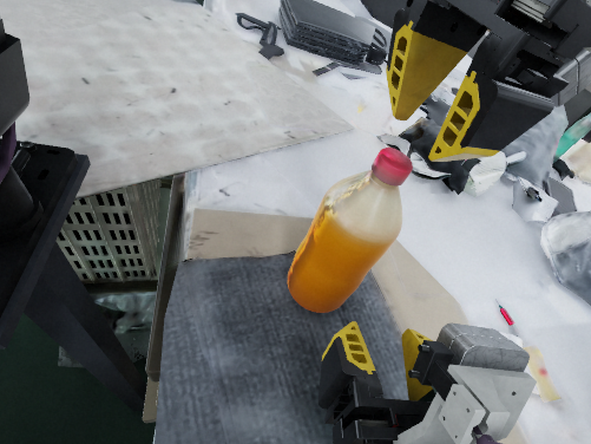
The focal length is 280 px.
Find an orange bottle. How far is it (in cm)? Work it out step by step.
Location: (314, 279)
Edges: (311, 223), (376, 262)
Apparent span = sqrt((376 - 311)**2 + (262 - 223)**2) = 76 px
Actual span ~ 7.9 cm
Distance = focal length * actual span / apparent span = 280 * 7.9 / 76 = 29.1 cm
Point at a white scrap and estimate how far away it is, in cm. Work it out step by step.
Location: (537, 203)
Edges: (521, 218), (539, 189)
Apparent span = sqrt((539 - 521)**2 + (218 - 189)**2) = 34 px
Actual span ~ 9.1 cm
Distance = focal length * actual span / apparent span = 280 * 9.1 / 34 = 74.9 cm
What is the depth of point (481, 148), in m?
0.177
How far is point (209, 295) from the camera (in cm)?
33.9
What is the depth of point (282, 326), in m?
0.345
